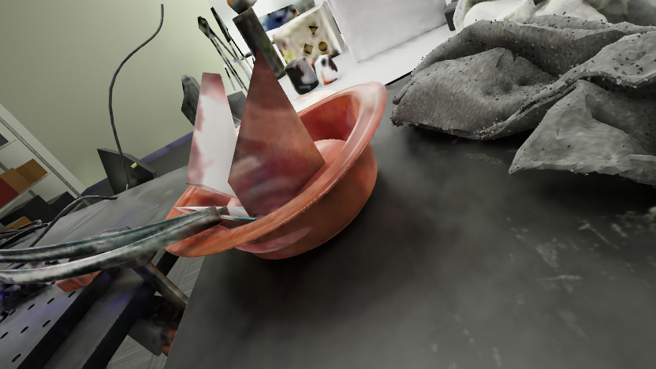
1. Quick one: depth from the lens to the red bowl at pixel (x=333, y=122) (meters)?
0.302
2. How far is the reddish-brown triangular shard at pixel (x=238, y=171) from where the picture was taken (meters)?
0.212
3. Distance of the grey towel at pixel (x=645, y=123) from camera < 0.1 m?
no
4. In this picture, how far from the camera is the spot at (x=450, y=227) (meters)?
0.186
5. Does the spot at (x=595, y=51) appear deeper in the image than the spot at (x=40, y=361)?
no
